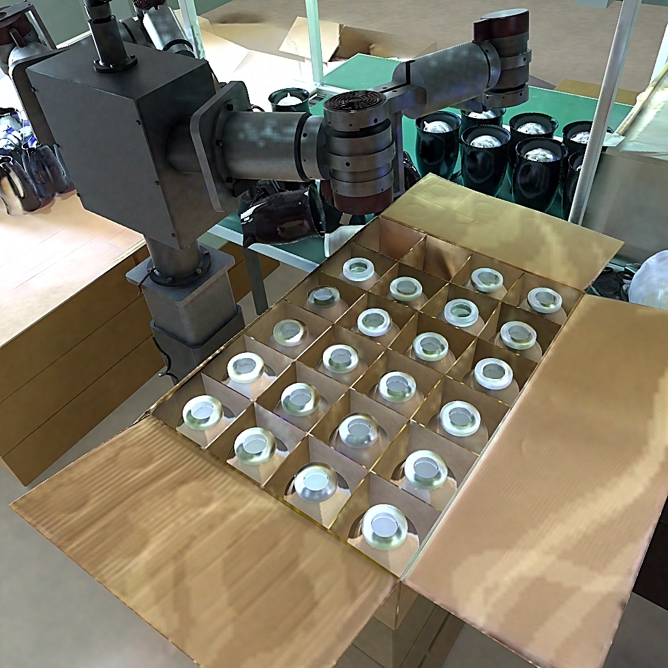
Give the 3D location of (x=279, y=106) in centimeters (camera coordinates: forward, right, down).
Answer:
(185.1, -16.5, -69.1)

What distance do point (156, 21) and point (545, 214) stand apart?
91.8 cm

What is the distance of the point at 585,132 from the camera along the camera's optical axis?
5.303 feet

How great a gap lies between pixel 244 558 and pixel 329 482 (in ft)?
0.512

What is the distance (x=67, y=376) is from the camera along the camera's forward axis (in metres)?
2.012

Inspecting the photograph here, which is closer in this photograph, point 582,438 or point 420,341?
point 582,438

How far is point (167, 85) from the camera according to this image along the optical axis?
93.3cm

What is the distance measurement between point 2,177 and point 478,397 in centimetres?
196.1

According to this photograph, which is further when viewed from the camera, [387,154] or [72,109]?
[72,109]

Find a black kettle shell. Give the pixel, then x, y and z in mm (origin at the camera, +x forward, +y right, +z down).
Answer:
(293, 226), at (1446, -95, -256)

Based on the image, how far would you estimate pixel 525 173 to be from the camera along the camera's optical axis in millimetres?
1561

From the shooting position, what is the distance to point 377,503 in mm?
870

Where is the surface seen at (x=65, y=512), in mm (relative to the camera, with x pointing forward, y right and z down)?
(735, -324, 215)

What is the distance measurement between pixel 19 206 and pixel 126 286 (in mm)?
558

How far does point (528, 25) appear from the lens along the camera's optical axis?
3.088 ft

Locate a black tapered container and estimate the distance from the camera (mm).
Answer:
[480,168], 1629 mm

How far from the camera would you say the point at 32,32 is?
4.079ft

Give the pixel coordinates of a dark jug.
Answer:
[17,179]

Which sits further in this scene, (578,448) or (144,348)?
(144,348)

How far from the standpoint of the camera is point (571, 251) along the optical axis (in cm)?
118.2
